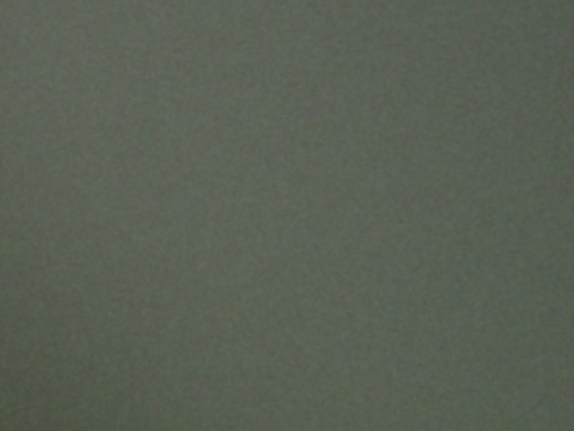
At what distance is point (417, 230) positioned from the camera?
42.8cm

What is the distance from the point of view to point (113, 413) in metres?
0.503

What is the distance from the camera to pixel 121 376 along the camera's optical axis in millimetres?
497

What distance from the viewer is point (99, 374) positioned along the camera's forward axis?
50.2cm

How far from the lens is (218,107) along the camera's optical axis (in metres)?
0.453

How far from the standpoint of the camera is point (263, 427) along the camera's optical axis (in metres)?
0.472

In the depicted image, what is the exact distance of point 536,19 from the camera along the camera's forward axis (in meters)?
0.395

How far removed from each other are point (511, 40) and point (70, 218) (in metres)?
0.103

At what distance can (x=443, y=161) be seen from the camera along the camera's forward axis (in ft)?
1.372

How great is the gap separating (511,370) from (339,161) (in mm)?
28

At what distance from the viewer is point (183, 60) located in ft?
1.495

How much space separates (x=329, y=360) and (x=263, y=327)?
0.039 ft

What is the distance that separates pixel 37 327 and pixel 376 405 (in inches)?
2.85

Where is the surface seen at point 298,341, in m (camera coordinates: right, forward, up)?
(0.001, 0.458, -0.012)

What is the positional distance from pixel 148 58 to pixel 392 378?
43 millimetres

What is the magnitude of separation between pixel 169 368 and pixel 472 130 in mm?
83

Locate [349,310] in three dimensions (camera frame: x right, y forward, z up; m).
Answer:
(0.006, 0.446, -0.009)

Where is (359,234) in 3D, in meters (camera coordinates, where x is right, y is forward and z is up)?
(0.007, 0.438, -0.002)

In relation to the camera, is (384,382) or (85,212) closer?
(384,382)
